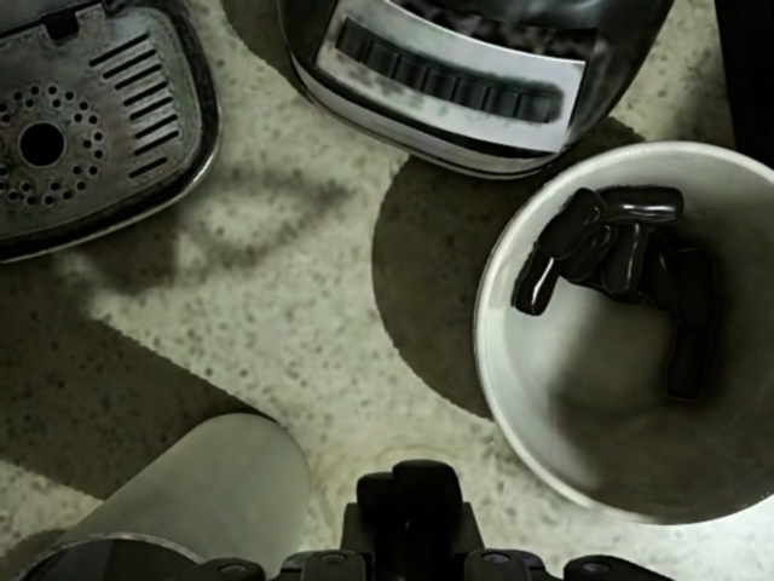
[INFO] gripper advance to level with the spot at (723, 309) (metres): 0.193
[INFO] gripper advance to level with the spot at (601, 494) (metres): 0.139
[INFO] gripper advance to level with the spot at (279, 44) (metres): 0.205
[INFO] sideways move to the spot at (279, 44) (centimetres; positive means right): -5.8
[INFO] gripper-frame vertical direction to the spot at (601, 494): down
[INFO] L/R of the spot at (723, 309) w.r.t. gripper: right
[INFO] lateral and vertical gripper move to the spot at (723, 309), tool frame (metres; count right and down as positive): [0.159, -0.048]
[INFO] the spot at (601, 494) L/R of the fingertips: right
